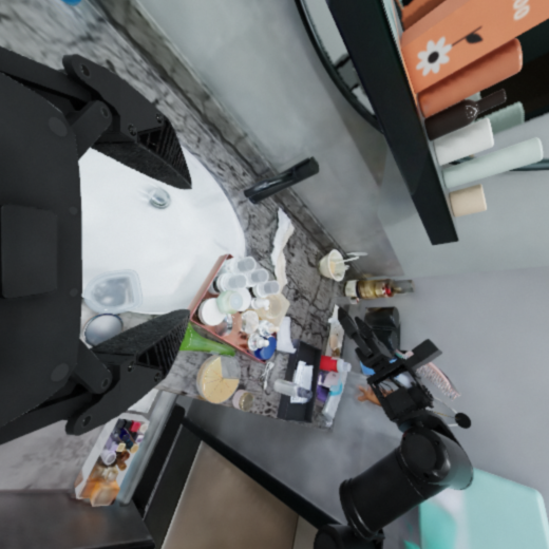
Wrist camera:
From this vantage point, how far off is the spot at pixel (58, 478), in centimetres? Leave out the unit.
Answer:
60
From this vantage point, how far off is the pale green cylinder seen at (472, 173), in centimetres? Leave out the unit.
Answer:
36
From this vantage point, how far off is the spot at pixel (84, 15), in centimetres? Leave out the unit.
Answer:
37
From this vantage point, how far off is the spot at pixel (20, 446), in centimetres? Leave out the unit.
Answer:
56
From this vantage point, how far off is the spot at pixel (440, 314), in centimetres? Leave out the unit.
Answer:
71
From this vantage point, how far off is the spot at pixel (490, 541), in centimetres? Leave out the unit.
Answer:
42
Ranking the spot at pixel (417, 54) and the spot at pixel (481, 517) by distance from the camera, which comes out farther?
Answer:
spot at pixel (481, 517)
how far is it the pale green cylinder seen at (472, 173) to the spot at pixel (84, 15)
In centimetres, please. Leave out the unit.
Answer:
72
